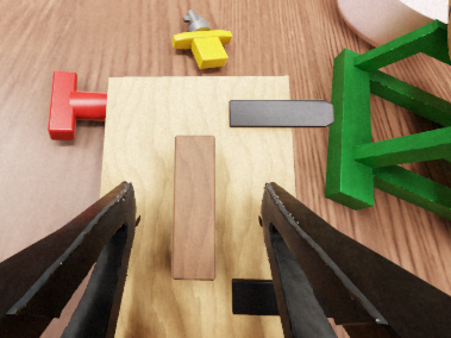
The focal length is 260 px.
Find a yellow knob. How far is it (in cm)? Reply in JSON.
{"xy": [202, 50], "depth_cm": 17.6}
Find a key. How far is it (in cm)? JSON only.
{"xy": [63, 121], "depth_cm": 12.8}
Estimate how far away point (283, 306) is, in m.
0.07
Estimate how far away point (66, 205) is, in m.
0.13
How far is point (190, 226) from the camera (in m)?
0.08
